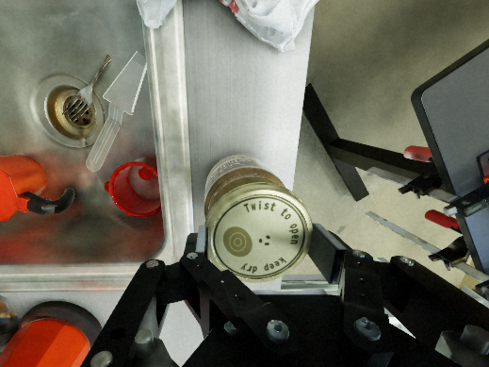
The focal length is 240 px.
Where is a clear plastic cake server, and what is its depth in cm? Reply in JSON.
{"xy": [123, 93], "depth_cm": 37.8}
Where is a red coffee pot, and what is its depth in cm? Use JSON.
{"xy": [9, 191], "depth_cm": 35.7}
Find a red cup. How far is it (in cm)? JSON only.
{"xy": [120, 188], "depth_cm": 40.2}
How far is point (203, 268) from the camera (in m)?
0.109
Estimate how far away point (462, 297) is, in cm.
8.9
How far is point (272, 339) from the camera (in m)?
0.065
